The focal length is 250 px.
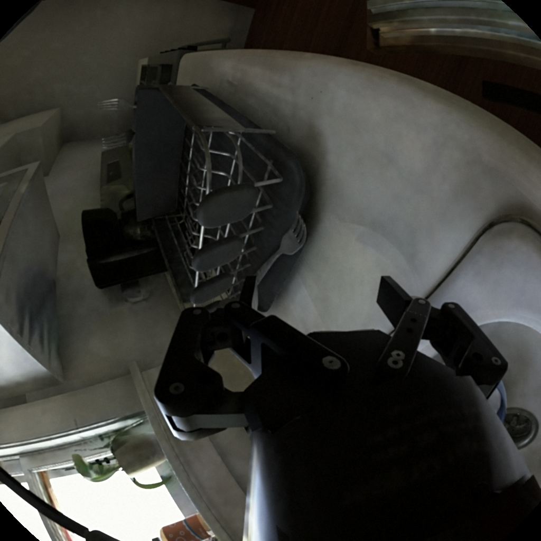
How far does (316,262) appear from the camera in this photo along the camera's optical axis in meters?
0.286

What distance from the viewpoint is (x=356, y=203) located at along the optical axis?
0.719 ft

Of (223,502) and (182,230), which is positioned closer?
(223,502)

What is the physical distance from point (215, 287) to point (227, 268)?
0.594ft

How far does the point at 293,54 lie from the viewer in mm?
224

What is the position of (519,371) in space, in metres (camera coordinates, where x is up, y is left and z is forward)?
(-0.155, -0.383, 0.212)

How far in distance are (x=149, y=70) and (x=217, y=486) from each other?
4.517 feet

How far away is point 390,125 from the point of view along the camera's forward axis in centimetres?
16.4

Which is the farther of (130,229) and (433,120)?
(130,229)

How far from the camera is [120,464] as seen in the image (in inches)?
12.50

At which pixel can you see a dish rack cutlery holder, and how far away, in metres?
[153,130], 0.371 metres

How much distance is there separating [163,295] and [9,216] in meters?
0.507

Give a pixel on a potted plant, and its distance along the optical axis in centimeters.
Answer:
[129,458], 33.4 centimeters

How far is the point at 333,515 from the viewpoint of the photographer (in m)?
0.023

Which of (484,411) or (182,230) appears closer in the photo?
(484,411)

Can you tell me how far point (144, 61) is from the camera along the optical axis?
0.998 meters

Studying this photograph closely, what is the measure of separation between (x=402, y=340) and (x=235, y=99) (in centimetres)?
41.4

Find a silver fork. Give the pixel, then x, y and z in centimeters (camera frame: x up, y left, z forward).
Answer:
[290,248], at (2.5, -2.3, 28.1)

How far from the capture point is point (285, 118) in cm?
26.2

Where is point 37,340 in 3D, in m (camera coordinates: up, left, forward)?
(-0.154, 0.512, 0.348)
